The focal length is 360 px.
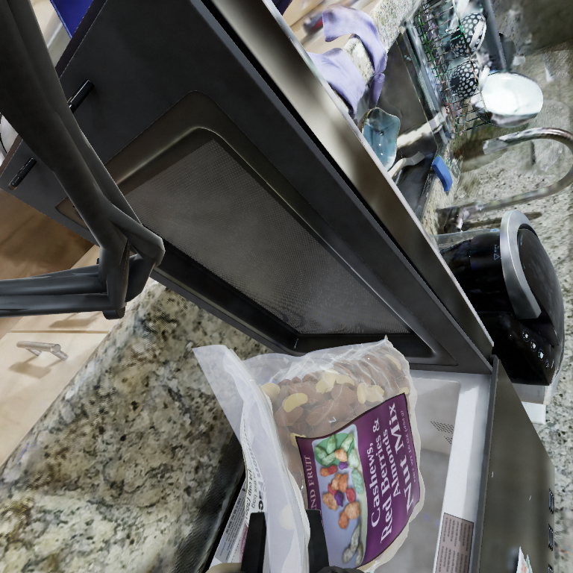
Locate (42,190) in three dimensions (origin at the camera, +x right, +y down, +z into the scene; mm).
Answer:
(-180, -71, 266)

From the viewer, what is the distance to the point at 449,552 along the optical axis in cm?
27.6

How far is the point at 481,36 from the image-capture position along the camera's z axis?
3.398 feet

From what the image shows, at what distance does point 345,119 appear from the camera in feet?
0.589

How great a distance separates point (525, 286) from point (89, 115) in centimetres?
47.0

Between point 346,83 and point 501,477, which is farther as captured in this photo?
point 346,83

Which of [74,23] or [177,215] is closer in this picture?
[177,215]

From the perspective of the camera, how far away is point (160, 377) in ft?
1.309

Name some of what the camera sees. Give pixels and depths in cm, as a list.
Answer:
- blue sponge (448, 181): 112.9 cm
- dish rack (418, 29): 108.3 cm
- food bag (318, 415): 16.3 cm

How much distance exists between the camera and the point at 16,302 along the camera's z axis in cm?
9.5

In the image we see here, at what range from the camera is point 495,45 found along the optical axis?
3.650 ft

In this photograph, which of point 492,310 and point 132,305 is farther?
point 492,310

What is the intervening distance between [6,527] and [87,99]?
0.336m

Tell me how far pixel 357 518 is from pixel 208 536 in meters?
0.342

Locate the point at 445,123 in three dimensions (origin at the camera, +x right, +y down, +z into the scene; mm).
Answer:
(509, -523, 1156)

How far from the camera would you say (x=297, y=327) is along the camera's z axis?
42.5 centimetres

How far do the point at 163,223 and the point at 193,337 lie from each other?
180 mm

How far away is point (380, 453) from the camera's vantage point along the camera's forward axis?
0.190m
